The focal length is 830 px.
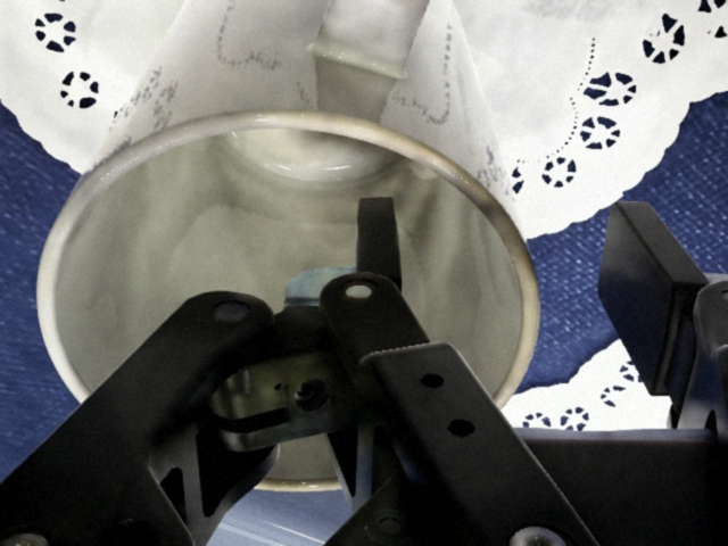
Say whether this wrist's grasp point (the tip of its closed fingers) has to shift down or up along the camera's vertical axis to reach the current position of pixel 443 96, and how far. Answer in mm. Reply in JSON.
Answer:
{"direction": "up", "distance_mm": 25}

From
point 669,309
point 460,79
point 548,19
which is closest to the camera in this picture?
point 669,309

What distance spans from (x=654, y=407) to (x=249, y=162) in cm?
19.4

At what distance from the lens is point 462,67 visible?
0.177 meters

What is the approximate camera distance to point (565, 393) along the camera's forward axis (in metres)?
0.331

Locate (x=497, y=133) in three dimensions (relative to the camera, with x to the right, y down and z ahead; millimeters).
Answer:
(42, -44, 261)

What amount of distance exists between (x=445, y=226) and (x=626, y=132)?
8.2 centimetres

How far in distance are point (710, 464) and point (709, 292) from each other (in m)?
0.039

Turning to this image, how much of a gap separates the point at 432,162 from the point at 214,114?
34 mm

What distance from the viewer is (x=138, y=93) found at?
0.502 feet

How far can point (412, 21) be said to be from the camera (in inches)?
5.25

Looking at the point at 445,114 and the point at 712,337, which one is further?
the point at 445,114

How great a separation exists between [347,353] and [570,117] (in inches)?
6.74

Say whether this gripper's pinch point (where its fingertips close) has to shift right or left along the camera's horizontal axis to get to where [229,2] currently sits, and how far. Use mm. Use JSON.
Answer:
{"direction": "left", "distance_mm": 55}

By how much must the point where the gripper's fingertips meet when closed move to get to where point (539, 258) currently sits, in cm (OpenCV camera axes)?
(3.5, 0.2, 12.2)

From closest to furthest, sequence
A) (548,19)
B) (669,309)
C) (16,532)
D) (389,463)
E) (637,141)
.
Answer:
(16,532)
(389,463)
(669,309)
(548,19)
(637,141)

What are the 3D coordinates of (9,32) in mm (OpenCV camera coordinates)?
(-102, -69, 239)

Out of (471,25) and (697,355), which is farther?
(471,25)

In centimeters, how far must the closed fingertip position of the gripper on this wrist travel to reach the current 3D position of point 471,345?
2.3

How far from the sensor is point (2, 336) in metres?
0.320

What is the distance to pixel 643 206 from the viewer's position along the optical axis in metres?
0.162

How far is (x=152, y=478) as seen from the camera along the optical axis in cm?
8.8

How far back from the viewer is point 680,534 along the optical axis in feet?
0.280

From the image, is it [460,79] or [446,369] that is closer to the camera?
[446,369]

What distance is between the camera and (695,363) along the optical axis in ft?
0.395

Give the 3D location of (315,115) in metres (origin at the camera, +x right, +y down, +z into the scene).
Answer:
(-0.007, -0.024, 0.124)

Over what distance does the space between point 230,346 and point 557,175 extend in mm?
184
